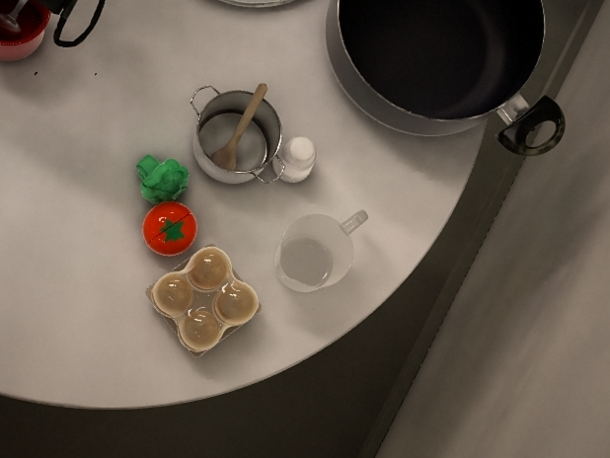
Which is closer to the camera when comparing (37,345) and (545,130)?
(37,345)

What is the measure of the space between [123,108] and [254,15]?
0.630 feet

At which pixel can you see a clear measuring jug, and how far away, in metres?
[301,254], 1.803 metres

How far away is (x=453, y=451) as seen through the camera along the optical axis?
1.974m

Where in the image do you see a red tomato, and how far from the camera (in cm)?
[165, 228], 173.6 cm

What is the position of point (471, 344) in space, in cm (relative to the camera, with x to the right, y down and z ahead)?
(23.3, 16.3, 220.7)

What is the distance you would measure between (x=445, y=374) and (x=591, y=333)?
0.611 m

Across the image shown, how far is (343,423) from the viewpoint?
2.544 meters

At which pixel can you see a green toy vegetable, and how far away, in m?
(167,177), 1.742 m

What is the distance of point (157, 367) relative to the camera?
1751 mm

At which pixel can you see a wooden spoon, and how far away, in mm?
(225,153), 1788 mm

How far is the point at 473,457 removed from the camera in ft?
6.119

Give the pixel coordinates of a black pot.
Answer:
(400, 76)

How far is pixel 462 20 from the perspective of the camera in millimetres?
1892

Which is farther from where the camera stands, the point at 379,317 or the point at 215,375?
the point at 379,317

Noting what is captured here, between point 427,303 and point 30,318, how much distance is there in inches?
39.68

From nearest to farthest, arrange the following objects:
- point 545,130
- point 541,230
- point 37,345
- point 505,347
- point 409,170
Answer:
point 37,345, point 409,170, point 505,347, point 541,230, point 545,130

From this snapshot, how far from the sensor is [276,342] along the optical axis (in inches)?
70.09

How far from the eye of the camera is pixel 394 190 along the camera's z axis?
183.8 centimetres

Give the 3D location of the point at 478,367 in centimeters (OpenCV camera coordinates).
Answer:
(23.0, 18.4, 209.1)

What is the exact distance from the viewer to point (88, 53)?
5.918 feet

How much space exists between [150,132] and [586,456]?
0.637 metres
